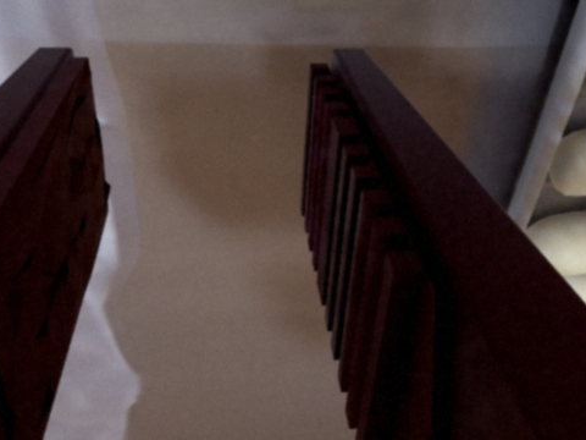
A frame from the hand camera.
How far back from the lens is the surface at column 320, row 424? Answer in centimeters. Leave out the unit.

51.0

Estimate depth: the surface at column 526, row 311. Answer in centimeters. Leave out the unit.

3.3

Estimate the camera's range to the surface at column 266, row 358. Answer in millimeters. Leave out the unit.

412

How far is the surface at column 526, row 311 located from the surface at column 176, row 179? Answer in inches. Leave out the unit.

9.8

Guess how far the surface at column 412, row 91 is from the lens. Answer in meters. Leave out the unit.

0.245

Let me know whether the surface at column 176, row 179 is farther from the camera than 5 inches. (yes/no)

yes

